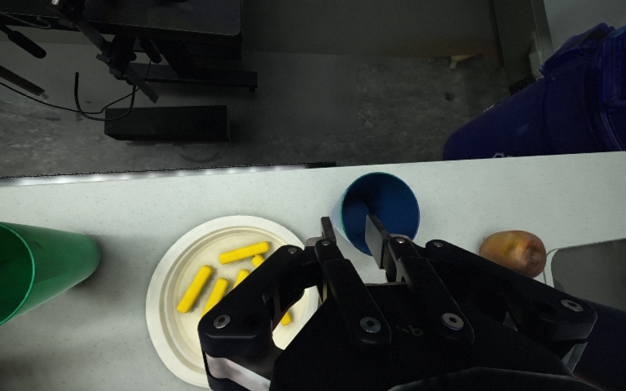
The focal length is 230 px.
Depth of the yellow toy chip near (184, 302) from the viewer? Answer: Estimated at 23.5 cm.
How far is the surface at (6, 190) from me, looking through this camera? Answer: It's roughly 22.8 cm from the lens.
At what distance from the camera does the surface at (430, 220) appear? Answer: Close to 30.9 cm.
